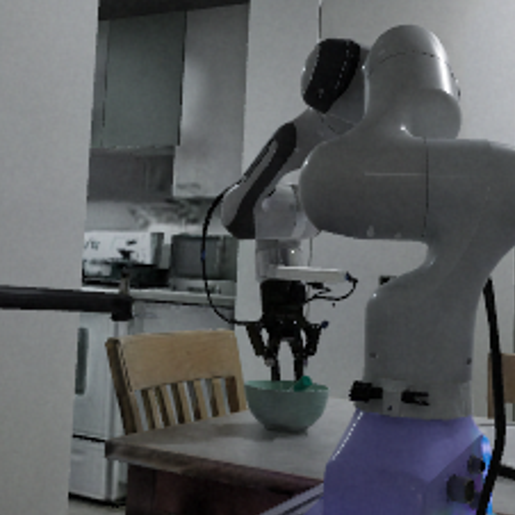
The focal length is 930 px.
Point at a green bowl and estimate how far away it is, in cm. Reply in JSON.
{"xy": [276, 406], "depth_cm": 155.8}
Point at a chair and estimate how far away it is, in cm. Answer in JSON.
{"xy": [201, 349], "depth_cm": 193.3}
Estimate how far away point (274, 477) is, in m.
1.283
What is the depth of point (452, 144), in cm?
95.4
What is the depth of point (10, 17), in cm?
246.1
